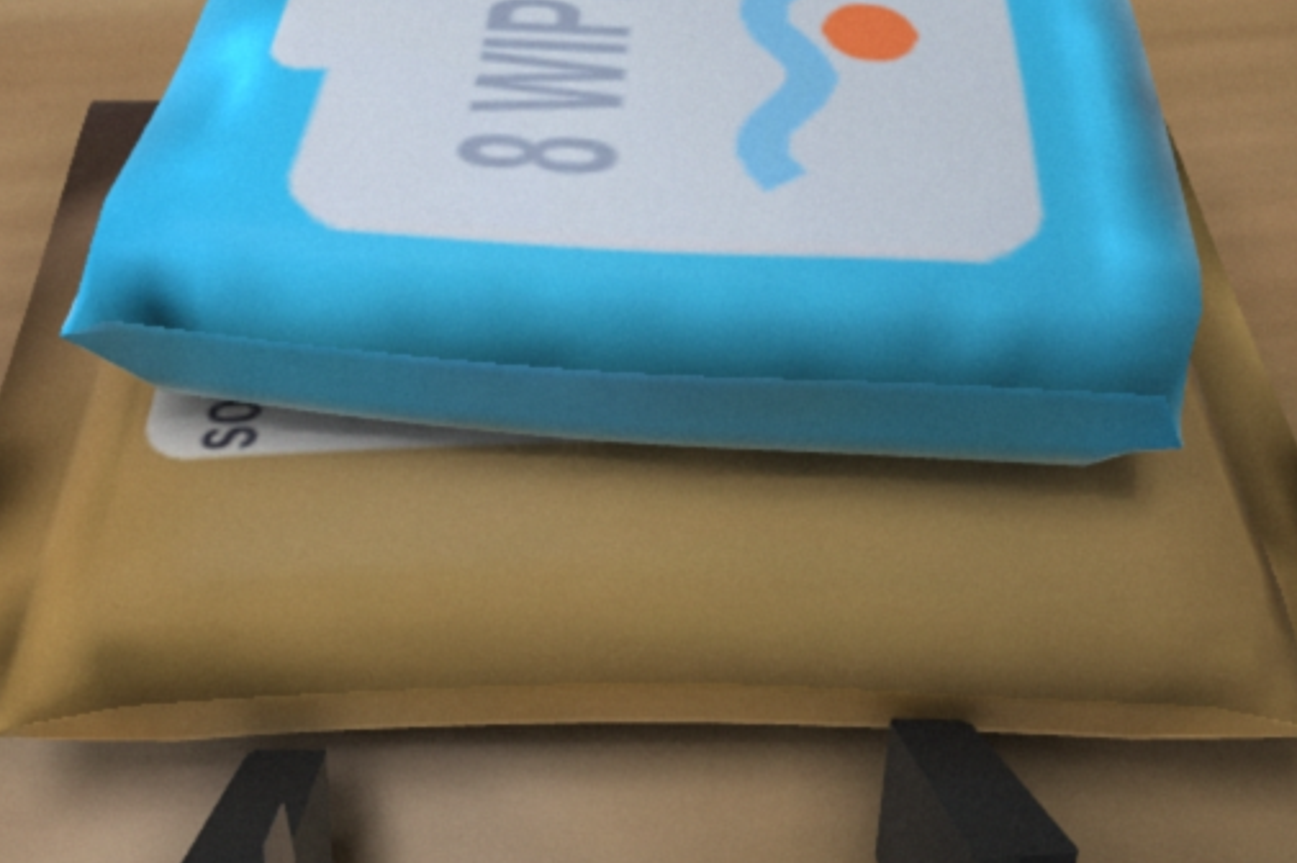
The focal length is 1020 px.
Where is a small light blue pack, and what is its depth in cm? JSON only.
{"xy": [828, 193], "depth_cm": 6.9}
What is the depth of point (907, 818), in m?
0.088
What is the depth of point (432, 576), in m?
0.080
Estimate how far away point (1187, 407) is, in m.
0.087
